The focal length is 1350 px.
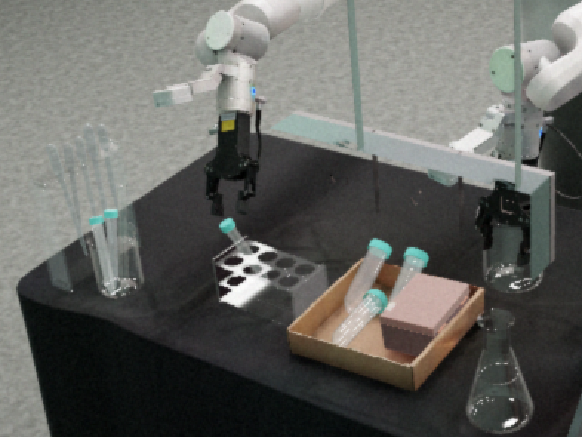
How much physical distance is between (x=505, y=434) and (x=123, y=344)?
60.3 centimetres

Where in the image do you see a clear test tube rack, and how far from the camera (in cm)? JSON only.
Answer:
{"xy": [277, 307], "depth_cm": 197.0}

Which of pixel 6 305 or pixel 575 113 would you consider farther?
pixel 6 305

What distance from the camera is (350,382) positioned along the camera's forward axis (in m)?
1.809

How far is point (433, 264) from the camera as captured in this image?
203.5 centimetres

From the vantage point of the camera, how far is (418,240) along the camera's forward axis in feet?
6.882

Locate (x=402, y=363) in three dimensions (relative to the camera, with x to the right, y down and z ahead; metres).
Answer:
(0.150, 0.196, 1.831)

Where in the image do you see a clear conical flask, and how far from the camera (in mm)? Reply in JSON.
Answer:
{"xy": [492, 393], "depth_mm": 1661}

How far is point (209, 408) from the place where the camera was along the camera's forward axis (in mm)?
1928

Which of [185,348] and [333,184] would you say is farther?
[333,184]

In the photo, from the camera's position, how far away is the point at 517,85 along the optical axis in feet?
3.344

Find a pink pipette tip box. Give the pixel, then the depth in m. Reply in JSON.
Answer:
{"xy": [430, 302], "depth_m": 1.847}

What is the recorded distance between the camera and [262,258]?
210.4cm

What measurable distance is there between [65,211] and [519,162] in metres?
2.912

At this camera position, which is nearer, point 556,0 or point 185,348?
point 185,348

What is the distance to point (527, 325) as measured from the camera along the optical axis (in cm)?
187.4

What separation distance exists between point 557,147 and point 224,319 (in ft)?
2.362

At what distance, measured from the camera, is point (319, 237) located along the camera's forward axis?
2.137 metres

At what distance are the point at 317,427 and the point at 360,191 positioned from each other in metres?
0.563

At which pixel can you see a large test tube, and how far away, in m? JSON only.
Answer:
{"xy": [356, 323], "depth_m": 1.878}

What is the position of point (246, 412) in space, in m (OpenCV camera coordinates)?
(-0.061, 0.267, 1.878)
